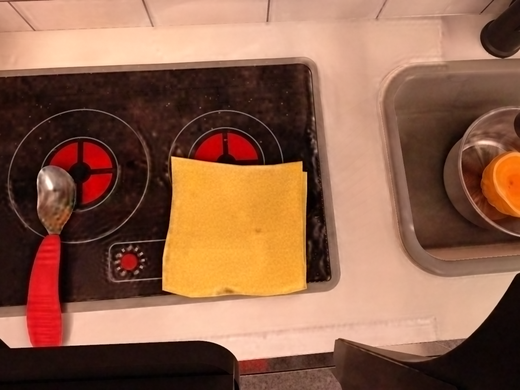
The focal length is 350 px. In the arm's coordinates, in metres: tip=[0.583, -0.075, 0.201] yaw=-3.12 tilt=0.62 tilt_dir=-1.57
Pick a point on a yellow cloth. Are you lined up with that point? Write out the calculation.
Yellow cloth: at (238, 250)
Where the gripper would land if lowered vertically: (247, 311)
Gap right in the image ≈ -0.006 m
Gap up in the image ≈ 0.046 m
Image right, in the arm's axes = (cos(yaw), sin(yaw)) = (cos(-3.12), sin(-3.12)) = (-1.000, -0.022)
Image up, in the arm's axes = (-sin(yaw), cos(yaw)) = (0.022, -1.000)
Move = gap right · image right + gap up · image up = -0.006 · (-1.000, -0.022) + 0.046 · (0.022, -1.000) = (0.007, -0.046) m
New position = tip + move = (0.583, -0.075) + (0.007, -0.046) = (0.590, -0.121) m
Distance to move = √(0.007² + (-0.046)²) = 0.047 m
Lined up (within 0.02 m)? 0.047 ≥ 0.02, so no
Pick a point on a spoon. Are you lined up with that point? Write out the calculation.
Spoon: at (40, 322)
Where the gripper would land if lowered vertically: (247, 311)
Gap right in the image ≈ -0.145 m
Gap up in the image ≈ 0.001 m
Image right, in the arm's axes = (cos(yaw), sin(yaw)) = (cos(-3.12), sin(-3.12)) = (-1.000, -0.022)
Image up, in the arm's axes = (-sin(yaw), cos(yaw)) = (0.022, -1.000)
Move = gap right · image right + gap up · image up = -0.145 · (-1.000, -0.022) + 0.001 · (0.022, -1.000) = (0.145, 0.002) m
New position = tip + move = (0.583, -0.075) + (0.145, 0.002) = (0.728, -0.073) m
Distance to move = √(0.145² + 0.002²) = 0.145 m
Lined up (within 0.02 m)? 0.145 ≥ 0.02, so no
